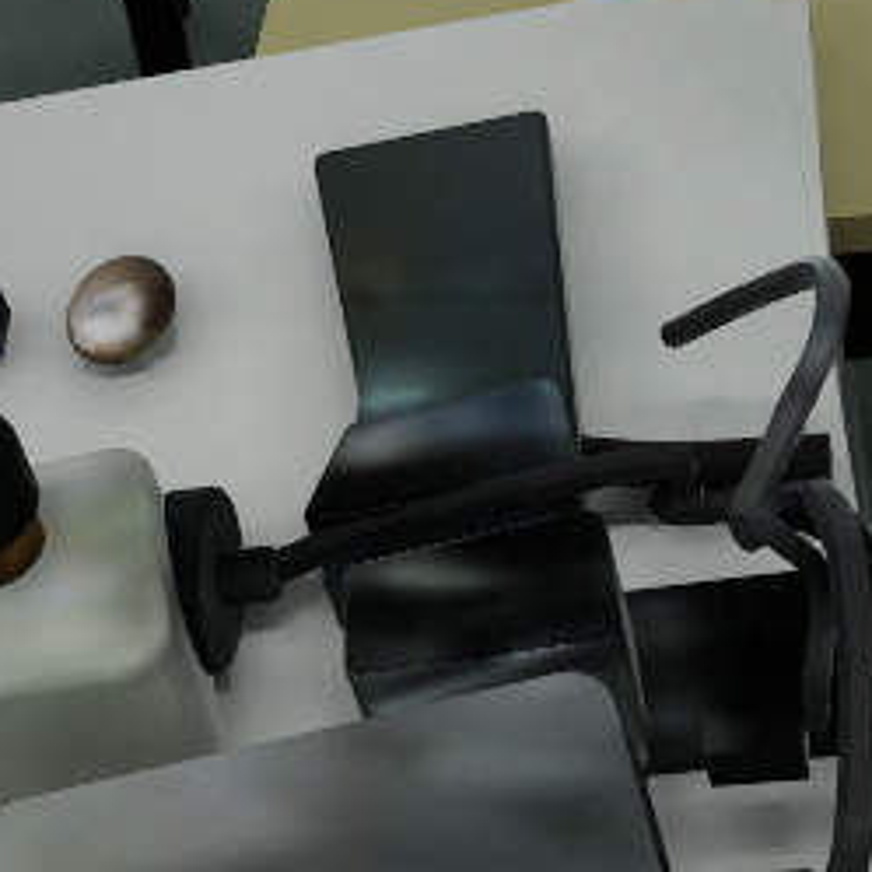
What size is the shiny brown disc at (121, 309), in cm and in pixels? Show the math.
Actual size ≈ 3.0 cm
Opposite edges: (67, 309), (174, 309)
Size in the image = 174 - 67 = 107 px
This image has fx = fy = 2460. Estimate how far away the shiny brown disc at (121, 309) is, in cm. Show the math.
Distance = focal length * actual size / size in the image = 2460 * 3.0 / 107 = 69.0 cm
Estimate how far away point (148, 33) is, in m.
1.606
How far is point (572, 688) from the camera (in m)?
0.513
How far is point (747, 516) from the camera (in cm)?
48.4
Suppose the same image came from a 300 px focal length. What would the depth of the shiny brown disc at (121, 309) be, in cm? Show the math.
Distance = focal length * actual size / size in the image = 300 * 3.0 / 107 = 8.4 cm
